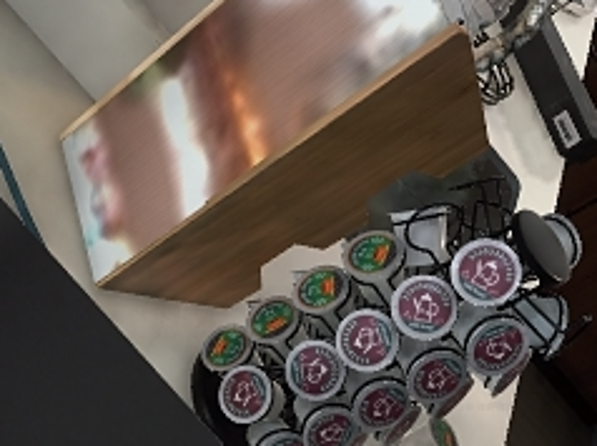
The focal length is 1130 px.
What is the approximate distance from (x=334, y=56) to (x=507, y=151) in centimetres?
109.7

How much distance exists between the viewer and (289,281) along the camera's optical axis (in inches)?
49.33

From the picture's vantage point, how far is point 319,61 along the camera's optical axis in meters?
0.882

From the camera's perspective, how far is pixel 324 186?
95.9cm

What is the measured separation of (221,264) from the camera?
40.95 inches

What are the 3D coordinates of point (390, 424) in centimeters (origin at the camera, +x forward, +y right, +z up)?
(95.2, 7.6, -16.8)

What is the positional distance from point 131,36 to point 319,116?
31.1 centimetres

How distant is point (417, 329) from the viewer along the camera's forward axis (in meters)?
0.884

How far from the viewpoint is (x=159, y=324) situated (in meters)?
1.054

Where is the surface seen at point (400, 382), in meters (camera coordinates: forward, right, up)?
(0.939, 0.083, -0.131)

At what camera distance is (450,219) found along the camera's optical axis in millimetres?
1971

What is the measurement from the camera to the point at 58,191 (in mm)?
1041

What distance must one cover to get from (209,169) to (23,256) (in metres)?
0.452

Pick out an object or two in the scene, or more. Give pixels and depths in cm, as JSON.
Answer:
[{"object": "long black box", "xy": [573, 126], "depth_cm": 208.5}, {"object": "wooden condiment organizer", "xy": [219, 176], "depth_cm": 93.2}, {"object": "black coffee pod rack", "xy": [538, 241], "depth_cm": 90.1}]

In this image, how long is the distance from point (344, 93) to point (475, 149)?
16.5 cm
